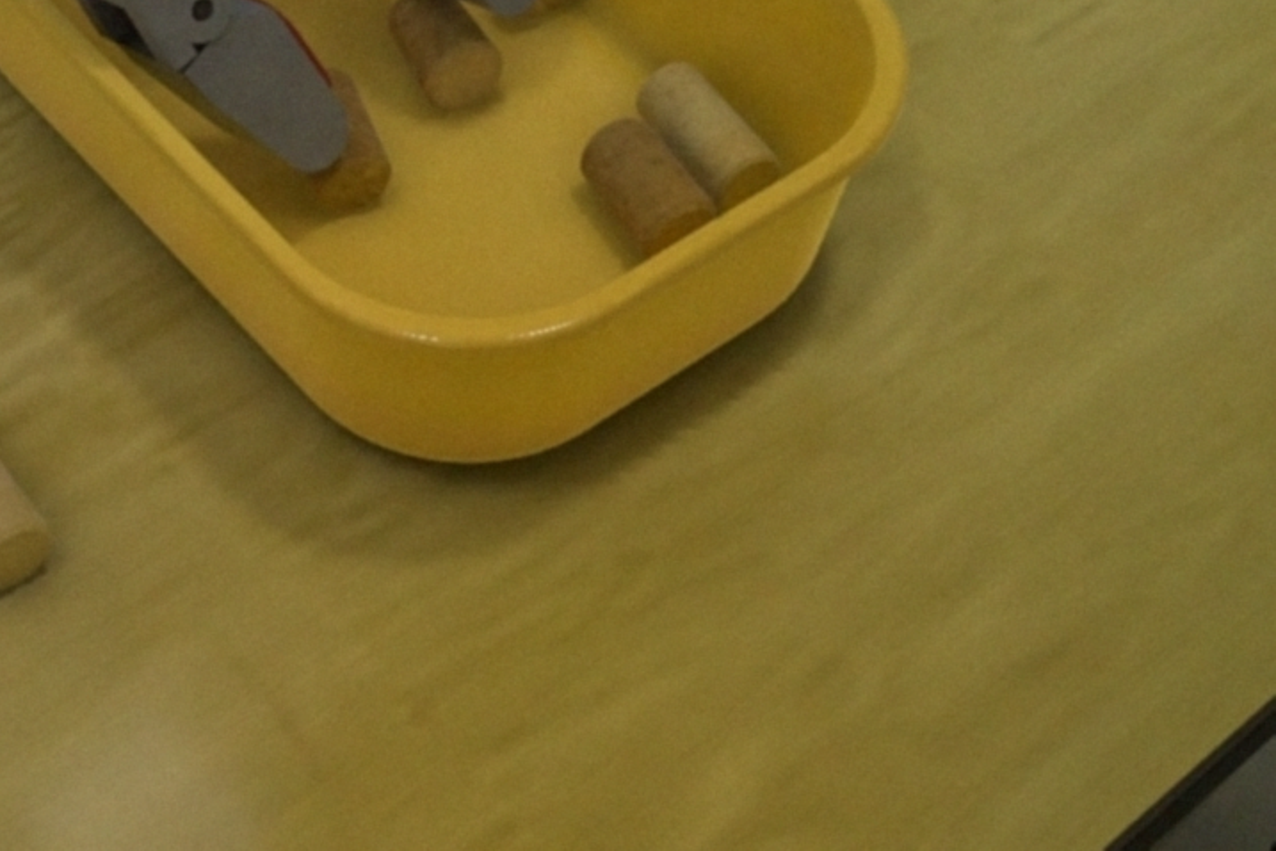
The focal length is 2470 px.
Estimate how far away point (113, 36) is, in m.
0.589
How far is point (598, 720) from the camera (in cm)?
52.7
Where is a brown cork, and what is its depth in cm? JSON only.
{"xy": [614, 164], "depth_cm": 61.0}
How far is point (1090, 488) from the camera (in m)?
0.570
